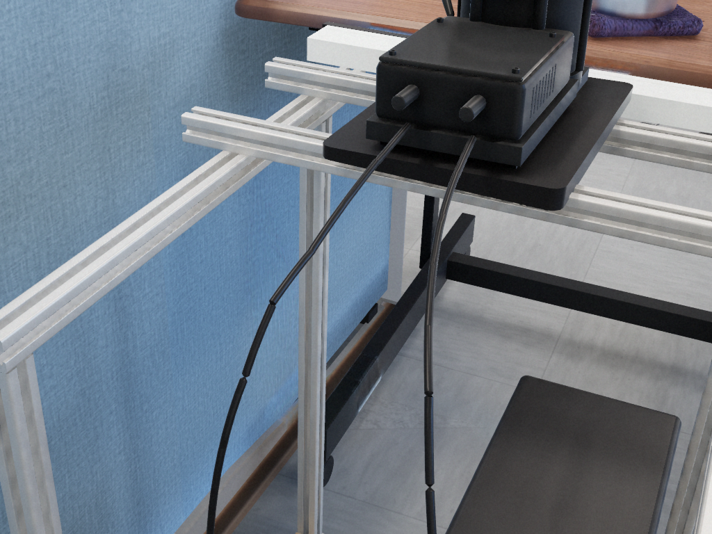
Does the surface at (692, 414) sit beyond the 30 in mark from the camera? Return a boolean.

True

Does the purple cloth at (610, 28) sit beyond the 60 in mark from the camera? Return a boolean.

False

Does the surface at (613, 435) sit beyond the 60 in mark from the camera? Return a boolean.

False

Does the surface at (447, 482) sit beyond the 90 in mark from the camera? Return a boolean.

False

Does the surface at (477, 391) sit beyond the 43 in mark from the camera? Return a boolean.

True

